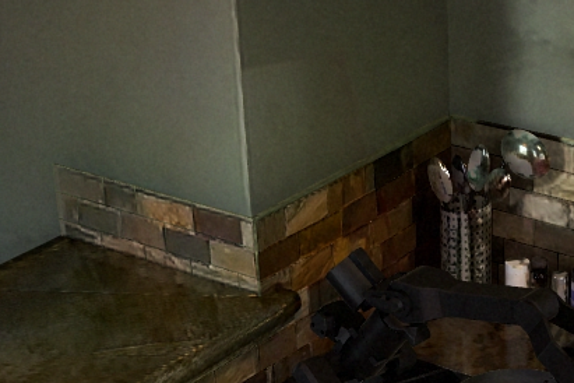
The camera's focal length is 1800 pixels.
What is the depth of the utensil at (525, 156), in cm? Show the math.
Real span: about 7.8 cm
Edges: (524, 178), (527, 131)
Span in pixels = sqrt((527 - 524)^2 + (178 - 131)^2) = 47 px
Distance = focal length * real span / span in pixels = 1800 * 7.8 / 47 = 298.7 cm
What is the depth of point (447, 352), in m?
2.885
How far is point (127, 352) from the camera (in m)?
2.592
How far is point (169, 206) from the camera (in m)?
2.793
